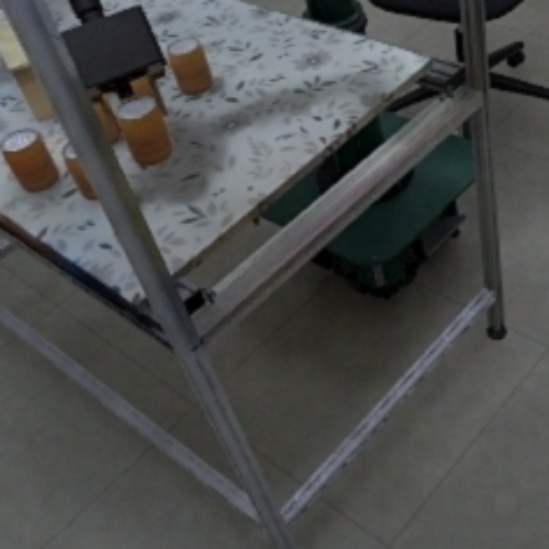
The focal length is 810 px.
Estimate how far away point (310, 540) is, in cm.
162.9
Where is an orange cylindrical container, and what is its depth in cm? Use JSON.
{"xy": [22, 154], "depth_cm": 128.0}
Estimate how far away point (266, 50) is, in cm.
157.3
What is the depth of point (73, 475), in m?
1.829
